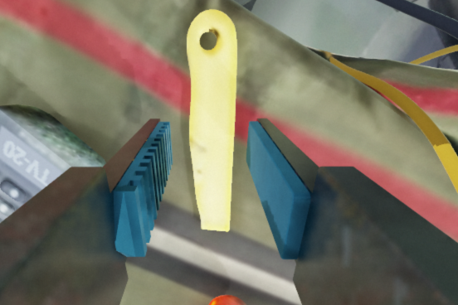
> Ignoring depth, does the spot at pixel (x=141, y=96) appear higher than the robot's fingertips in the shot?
Yes.
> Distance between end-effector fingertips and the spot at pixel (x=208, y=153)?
Roughly 11 mm.
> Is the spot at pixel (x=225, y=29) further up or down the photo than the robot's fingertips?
Up.
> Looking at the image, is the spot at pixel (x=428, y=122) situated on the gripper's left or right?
Right.
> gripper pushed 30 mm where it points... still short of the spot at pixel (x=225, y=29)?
No.
